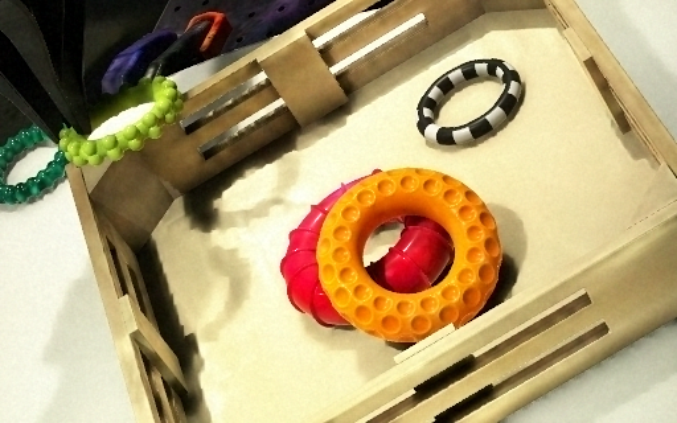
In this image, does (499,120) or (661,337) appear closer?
(661,337)

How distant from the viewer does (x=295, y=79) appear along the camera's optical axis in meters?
1.23

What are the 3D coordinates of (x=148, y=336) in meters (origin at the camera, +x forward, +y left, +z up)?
(1.120, 0.095, -0.063)

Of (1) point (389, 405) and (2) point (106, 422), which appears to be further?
(2) point (106, 422)

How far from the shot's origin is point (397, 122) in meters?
1.21

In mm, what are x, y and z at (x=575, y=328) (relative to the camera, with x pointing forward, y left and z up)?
(998, -106, -52)

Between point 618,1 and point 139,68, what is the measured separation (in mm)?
421

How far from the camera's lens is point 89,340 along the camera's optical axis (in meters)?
1.21

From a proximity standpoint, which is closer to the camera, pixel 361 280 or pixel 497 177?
pixel 361 280

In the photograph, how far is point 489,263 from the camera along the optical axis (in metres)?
1.06

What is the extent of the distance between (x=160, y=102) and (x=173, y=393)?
0.486ft

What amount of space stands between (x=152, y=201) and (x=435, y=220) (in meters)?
0.22

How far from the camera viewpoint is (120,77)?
1495 mm

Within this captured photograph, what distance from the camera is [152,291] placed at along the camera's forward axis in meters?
1.21

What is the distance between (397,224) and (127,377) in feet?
0.55

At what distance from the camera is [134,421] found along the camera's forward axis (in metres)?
1.14

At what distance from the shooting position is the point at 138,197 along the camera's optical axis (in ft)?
4.07
